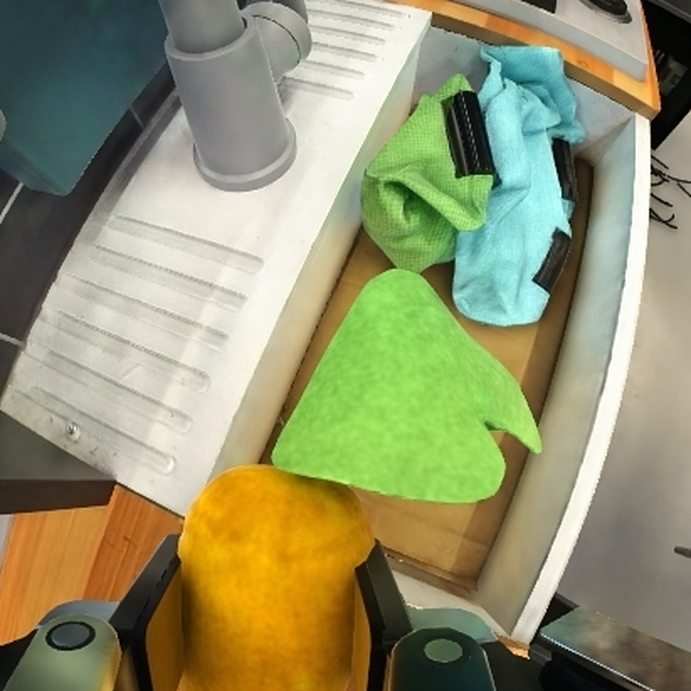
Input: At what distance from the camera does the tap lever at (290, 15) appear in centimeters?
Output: 13.5
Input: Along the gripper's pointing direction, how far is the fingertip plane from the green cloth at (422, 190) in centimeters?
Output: 10.1
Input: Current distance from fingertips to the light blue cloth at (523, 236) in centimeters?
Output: 25.2
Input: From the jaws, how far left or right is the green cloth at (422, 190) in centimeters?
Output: 6.0 right
